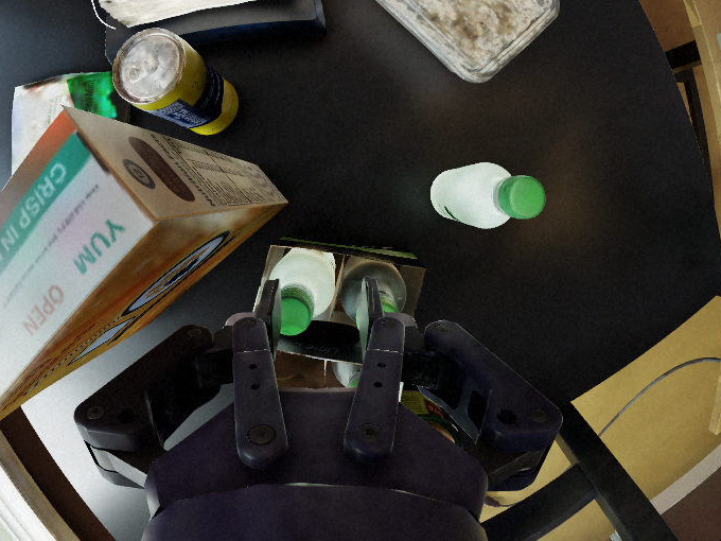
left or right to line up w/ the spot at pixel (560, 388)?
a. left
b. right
b
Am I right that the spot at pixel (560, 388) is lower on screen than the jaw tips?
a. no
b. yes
b
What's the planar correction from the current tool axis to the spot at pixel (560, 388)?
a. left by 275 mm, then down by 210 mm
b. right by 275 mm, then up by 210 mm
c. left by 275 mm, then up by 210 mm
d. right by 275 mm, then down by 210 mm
d
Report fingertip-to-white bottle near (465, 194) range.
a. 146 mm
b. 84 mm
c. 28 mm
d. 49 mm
a
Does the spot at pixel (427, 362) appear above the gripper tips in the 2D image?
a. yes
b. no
b
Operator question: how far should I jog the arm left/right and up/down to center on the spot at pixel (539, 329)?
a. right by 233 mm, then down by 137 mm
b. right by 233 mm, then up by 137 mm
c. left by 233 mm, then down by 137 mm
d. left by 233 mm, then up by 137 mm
a
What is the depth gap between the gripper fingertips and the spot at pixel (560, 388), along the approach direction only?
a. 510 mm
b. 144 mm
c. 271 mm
b
